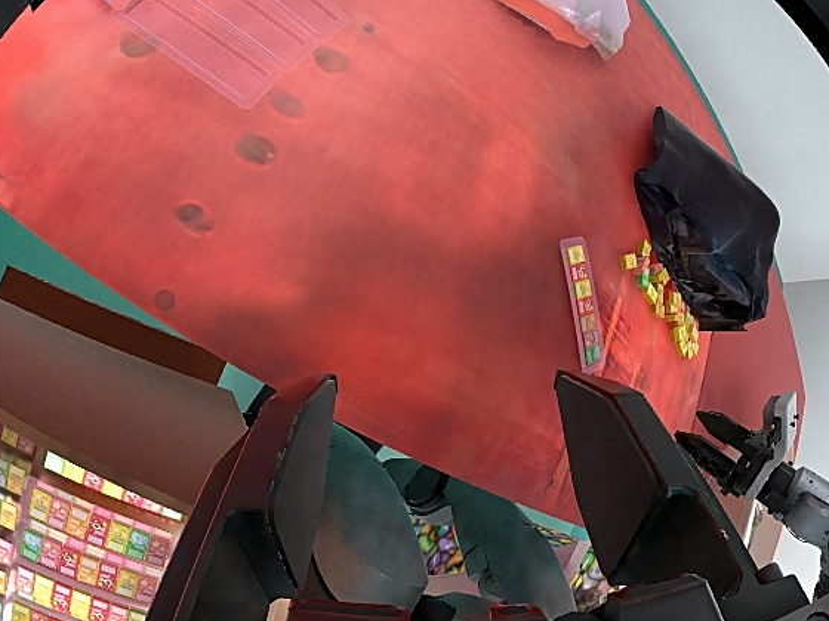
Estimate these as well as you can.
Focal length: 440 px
Operator: My fingers need to get to the empty clear tray at (205,42). Left or right, up or down, forward or back, by how much each? Answer in centimeters.
Robot: 16.3 centimeters to the left; 12.9 centimeters up; 20.9 centimeters forward
Operator: What's the planar correction from the current tool axis to the spot at (572,11)? Answer in centimeters.
Robot: 14.9 centimeters to the right; 19.3 centimeters up
Operator: If I want the jaws centered on the spot at (397,558) vertically in the wrist view, how far up or down do I go? Answer in centimeters.
Robot: 22.2 centimeters down
Operator: Should the TCP slide left or right to align with the filled clear tray at (591,349)?
Robot: Right
Operator: How far is the fingertip position from the spot at (584,305)? Answer in centimeters.
Robot: 34.3 centimeters
Operator: What lateral offset separates the spot at (397,558) from the gripper's fingertips? Answer in centimeters.
Robot: 2.0 centimeters to the left
Operator: How much more must the gripper move forward for its fingers to be level with the filled clear tray at (591,349)? Answer in centimeters.
Robot: 27.0 centimeters
